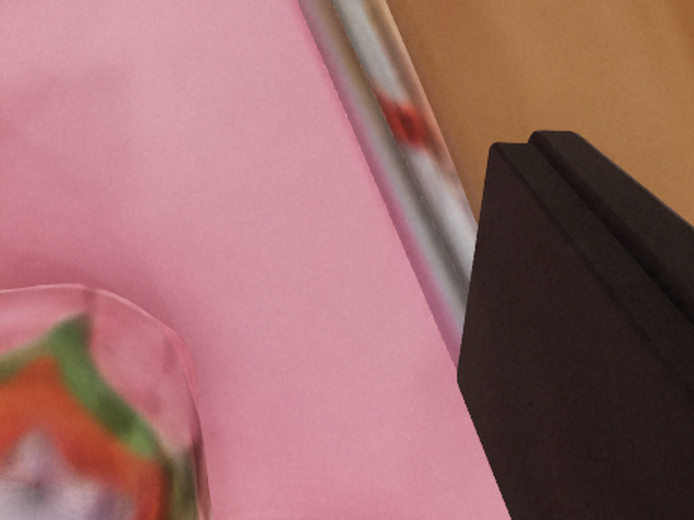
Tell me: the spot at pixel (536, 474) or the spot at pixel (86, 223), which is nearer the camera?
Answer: The spot at pixel (536, 474)
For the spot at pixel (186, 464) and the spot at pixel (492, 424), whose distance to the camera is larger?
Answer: The spot at pixel (186, 464)
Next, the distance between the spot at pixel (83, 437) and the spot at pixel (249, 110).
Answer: ~0.057 meters
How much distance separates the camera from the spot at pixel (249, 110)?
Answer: ~0.147 meters
